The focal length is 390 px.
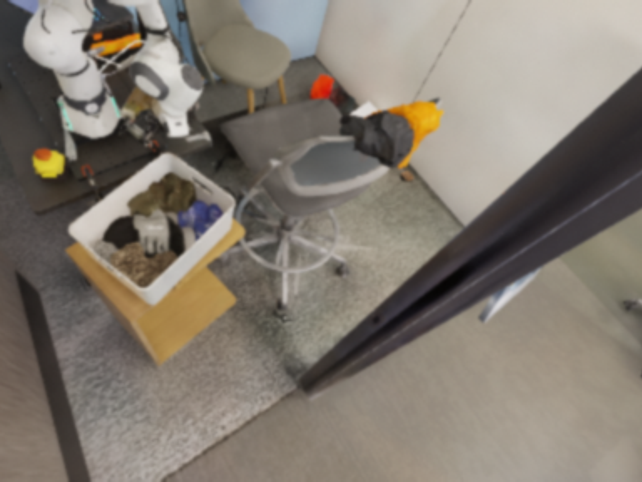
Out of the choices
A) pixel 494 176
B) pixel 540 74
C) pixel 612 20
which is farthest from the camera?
pixel 494 176

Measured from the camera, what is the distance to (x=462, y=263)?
0.672 m

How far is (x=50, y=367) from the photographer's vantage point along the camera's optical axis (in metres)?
1.449

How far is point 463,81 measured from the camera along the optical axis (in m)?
2.098

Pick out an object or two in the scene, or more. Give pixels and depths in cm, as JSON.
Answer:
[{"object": "olive green cloth", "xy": [176, 194], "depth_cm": 125.6}, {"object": "white box", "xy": [94, 226], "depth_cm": 111.7}, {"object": "grey office chair", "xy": [291, 179], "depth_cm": 119.2}, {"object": "yellow emergency stop button", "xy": [45, 159], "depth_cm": 110.4}]

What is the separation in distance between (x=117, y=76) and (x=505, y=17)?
1681 millimetres

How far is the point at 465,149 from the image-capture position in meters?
2.262

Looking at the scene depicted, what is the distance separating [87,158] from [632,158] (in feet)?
4.468

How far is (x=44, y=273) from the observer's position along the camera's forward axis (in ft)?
5.680

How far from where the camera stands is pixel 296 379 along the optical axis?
1.795m

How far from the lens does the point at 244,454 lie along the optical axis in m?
1.596

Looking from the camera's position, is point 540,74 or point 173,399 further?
point 540,74

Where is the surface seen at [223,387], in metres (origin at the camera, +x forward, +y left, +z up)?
(1.697, 0.434, -0.643)

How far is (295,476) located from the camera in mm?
1606

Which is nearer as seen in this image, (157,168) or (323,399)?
(157,168)

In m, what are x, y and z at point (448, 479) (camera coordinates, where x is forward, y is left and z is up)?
(1.755, -0.557, -1.048)

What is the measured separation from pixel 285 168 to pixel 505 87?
136.8 centimetres

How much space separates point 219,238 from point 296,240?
0.724 m
